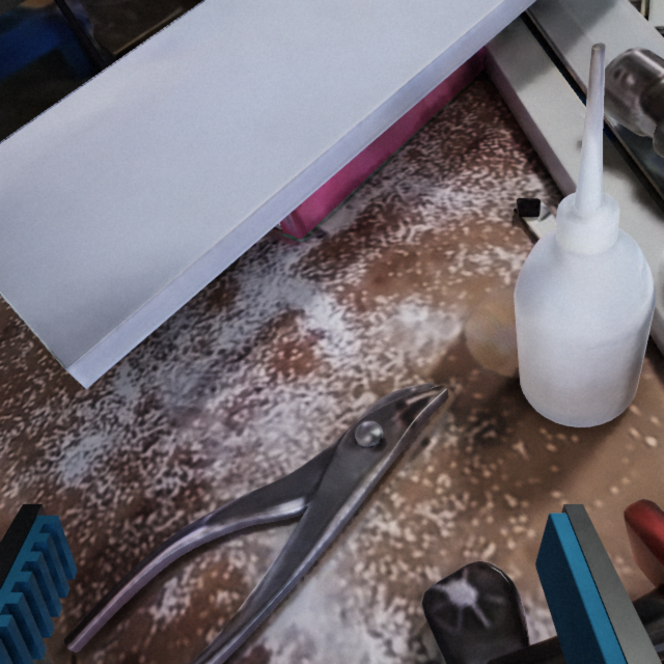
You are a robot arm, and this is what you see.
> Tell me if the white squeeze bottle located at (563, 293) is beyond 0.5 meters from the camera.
no
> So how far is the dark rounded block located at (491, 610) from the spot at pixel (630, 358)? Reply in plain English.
Straight-line distance, the dark rounded block located at (491, 610) to the spot at pixel (630, 358): 0.104 meters.
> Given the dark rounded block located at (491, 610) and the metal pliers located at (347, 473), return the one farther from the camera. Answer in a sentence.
Ranking the dark rounded block located at (491, 610) and the metal pliers located at (347, 473) by depth, the farther comes out as the metal pliers.
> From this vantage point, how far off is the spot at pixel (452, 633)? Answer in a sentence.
Looking through the camera, the spot at pixel (452, 633) is about 0.215 meters away.
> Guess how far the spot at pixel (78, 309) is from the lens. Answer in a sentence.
The depth of the spot at pixel (78, 309) is 0.278 meters.
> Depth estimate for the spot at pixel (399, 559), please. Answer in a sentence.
The distance between the lens and the spot at pixel (399, 559) is 0.261 meters.
